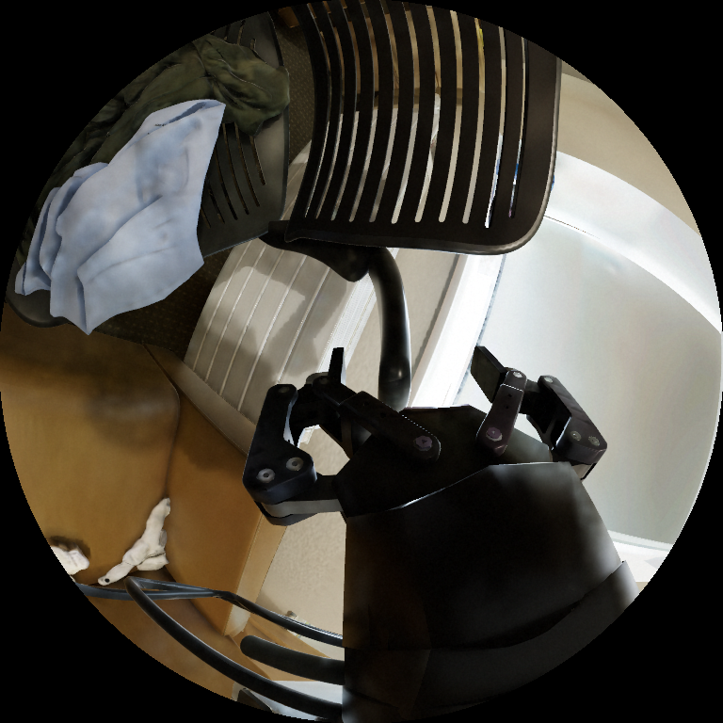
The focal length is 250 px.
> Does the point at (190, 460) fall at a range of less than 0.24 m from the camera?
No.
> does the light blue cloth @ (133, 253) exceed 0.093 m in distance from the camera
Yes.
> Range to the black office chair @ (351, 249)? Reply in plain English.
Looking through the camera, the black office chair @ (351, 249) is about 0.291 m away.
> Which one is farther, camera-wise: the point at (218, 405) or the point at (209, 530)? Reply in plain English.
As for the point at (218, 405) and the point at (209, 530), the farther away is the point at (218, 405).
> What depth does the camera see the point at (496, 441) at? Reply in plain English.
The point at (496, 441) appears at a camera distance of 0.071 m.
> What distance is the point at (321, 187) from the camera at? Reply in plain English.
From the viewpoint of this photo, the point at (321, 187) is 0.277 m away.
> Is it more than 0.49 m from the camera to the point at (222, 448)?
No.
